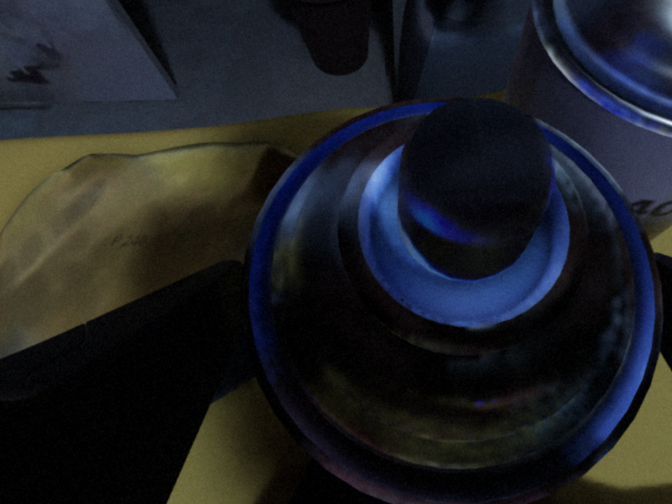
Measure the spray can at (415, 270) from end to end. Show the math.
Physical size ≈ 6.8 cm
Endpoints: (300, 155), (603, 457)
Size in pixels = √((603 − 300)² + (457 − 155)²) = 428 px
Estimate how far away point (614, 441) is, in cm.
7.0
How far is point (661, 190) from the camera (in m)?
0.114
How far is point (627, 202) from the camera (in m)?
0.086
